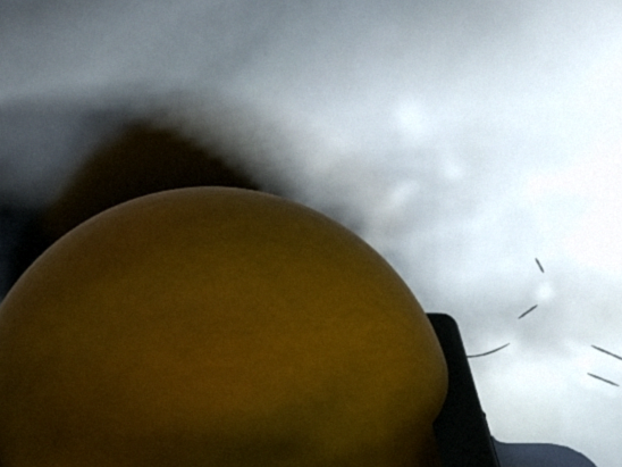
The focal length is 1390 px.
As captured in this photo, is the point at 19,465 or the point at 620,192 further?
the point at 620,192

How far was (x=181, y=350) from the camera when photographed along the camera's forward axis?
0.15 metres

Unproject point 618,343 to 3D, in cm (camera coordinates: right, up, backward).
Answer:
(4.5, -1.6, -20.9)

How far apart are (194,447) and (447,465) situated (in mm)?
29

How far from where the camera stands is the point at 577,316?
0.680 ft

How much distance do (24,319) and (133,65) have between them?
0.155 feet

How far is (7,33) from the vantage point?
0.631 feet

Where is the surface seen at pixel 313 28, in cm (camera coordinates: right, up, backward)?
(0.0, 2.8, -19.4)

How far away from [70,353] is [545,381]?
0.08 meters

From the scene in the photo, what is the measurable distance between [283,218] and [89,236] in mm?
23

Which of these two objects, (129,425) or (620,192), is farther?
(620,192)

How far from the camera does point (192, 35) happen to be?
194 millimetres

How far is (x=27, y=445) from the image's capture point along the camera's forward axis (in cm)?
15.7

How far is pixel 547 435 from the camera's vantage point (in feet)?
0.70

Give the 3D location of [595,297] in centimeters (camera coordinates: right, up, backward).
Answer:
(4.2, -0.9, -20.6)

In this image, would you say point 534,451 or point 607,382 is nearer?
point 534,451

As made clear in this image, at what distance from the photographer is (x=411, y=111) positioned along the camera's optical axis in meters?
0.20

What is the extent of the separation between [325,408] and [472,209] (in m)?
0.06

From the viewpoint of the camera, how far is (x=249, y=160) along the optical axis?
0.654 ft

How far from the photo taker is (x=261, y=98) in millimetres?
197
